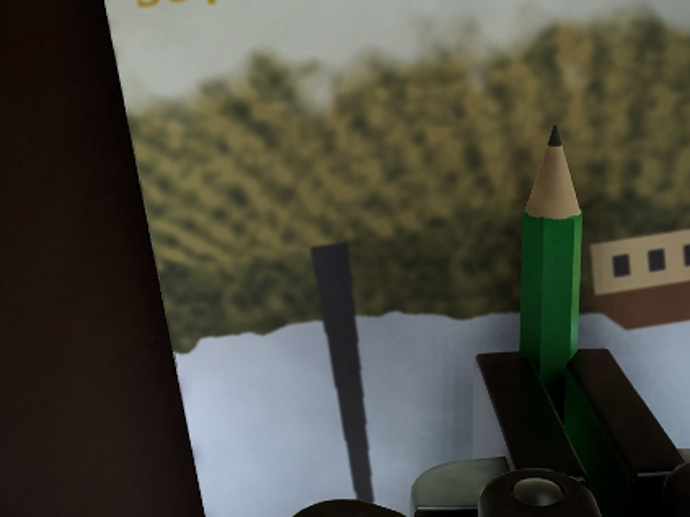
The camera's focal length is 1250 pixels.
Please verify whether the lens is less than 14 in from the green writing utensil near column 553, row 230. yep
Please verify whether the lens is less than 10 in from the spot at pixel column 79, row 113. yep
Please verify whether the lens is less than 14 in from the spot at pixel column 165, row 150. yep
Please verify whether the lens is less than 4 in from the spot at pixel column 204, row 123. nope
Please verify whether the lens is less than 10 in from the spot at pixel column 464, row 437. yep
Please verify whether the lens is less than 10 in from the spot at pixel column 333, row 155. yep
